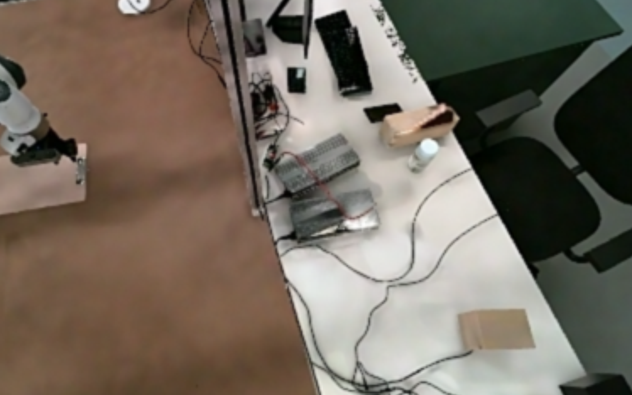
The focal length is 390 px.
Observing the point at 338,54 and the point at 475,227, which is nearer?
the point at 475,227

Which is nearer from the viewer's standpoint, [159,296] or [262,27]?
[159,296]

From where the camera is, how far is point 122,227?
1196 mm

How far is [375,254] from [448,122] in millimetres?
503

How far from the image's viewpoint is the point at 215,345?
43.31 inches

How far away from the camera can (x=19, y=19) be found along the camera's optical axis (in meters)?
1.472

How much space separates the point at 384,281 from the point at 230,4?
3.048 ft

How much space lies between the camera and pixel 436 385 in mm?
1128

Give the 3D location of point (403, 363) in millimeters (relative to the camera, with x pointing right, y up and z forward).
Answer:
(233, -455, 1139)

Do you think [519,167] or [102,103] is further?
[519,167]

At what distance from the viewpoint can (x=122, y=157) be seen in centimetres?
128.4

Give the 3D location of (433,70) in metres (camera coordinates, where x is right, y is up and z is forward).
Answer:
(0.447, 0.496, 1.544)

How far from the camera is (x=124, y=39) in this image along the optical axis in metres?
1.477

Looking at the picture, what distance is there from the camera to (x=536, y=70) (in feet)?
5.829

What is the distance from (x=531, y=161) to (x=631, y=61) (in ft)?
1.565

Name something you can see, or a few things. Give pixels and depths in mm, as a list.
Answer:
- power supply (323, 154): 1311 mm
- keyboard (342, 19): 1582 mm
- screen (294, 29): 1553 mm
- dark box (600, 394): 1066 mm

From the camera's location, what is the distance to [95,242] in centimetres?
117.0

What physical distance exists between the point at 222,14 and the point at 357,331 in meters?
0.931
